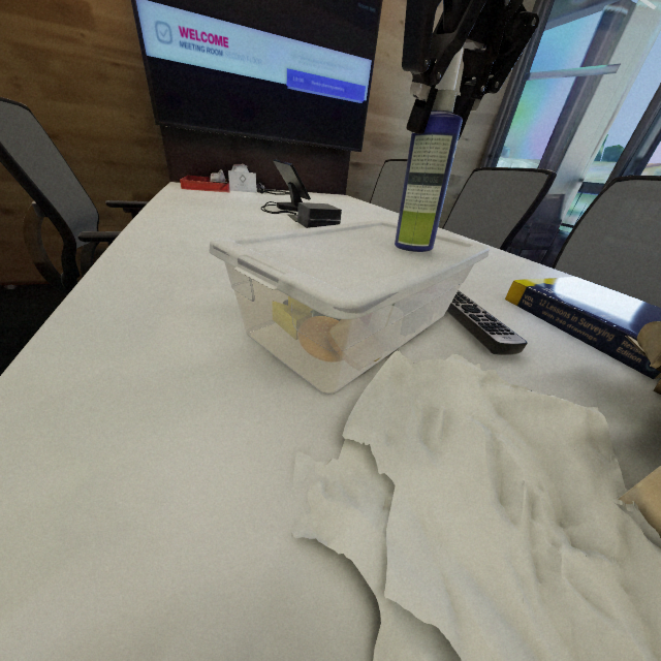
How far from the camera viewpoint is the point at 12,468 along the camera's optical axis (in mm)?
186

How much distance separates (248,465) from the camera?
0.204 m

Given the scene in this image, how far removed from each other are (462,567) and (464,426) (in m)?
0.091

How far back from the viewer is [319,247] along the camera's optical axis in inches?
12.66

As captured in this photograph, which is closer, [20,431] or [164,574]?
[164,574]

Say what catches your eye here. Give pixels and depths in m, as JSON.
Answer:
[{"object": "red tray", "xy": [192, 182], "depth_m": 1.437}, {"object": "white lid", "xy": [343, 274], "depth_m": 0.249}, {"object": "remote control", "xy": [466, 311], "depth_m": 0.425}, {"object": "chair", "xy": [29, 147], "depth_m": 0.943}]

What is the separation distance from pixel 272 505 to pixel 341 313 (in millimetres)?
138

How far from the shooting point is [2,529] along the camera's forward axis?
0.516 feet

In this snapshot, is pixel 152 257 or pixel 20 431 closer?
pixel 20 431

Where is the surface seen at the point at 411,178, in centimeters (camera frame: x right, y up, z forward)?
(9.2, 17.3, 30.8)

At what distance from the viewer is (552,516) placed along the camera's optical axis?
0.171 m

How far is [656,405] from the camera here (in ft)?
1.026

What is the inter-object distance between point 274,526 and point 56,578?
0.112 meters

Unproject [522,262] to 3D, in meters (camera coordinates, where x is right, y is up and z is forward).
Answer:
(0.583, 0.206, 0.824)

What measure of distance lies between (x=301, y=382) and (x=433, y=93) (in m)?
0.313

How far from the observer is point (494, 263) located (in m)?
0.780

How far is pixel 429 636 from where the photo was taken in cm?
13.6

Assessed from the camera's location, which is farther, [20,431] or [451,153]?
[451,153]
